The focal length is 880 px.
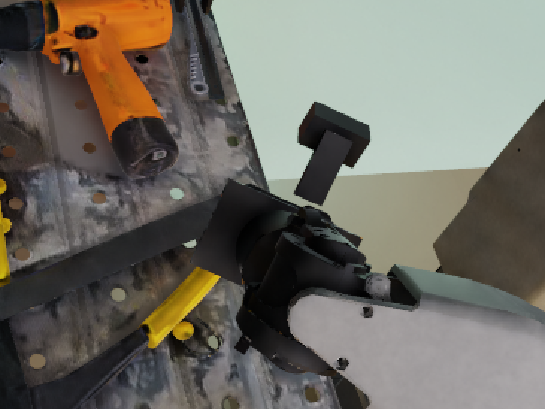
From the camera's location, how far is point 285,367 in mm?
488

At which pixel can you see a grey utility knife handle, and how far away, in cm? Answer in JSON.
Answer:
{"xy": [196, 73], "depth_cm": 85.0}

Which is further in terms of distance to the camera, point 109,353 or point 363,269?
point 109,353

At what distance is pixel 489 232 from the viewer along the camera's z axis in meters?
1.238

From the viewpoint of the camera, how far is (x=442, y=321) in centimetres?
45.7

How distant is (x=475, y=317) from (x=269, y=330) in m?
0.104

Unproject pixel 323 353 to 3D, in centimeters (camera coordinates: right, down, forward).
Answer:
(2.5, 7.6, 45.8)

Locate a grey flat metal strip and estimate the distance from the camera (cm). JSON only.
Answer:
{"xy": [139, 241], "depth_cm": 71.6}

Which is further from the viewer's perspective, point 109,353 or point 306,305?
point 109,353

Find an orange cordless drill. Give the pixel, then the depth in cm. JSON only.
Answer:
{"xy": [97, 42], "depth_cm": 79.0}

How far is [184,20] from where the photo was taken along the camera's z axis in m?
0.894

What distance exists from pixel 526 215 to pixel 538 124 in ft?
0.384

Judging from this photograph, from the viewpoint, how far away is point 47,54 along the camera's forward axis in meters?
0.807

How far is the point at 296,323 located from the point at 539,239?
2.496 feet

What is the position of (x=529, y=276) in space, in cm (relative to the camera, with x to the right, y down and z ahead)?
(32.0, 9.1, 117.1)

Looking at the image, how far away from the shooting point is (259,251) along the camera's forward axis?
54.8 cm

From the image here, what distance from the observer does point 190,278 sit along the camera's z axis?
27.75 inches

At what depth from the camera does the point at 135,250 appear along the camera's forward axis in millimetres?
709

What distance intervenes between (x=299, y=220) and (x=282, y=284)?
69mm
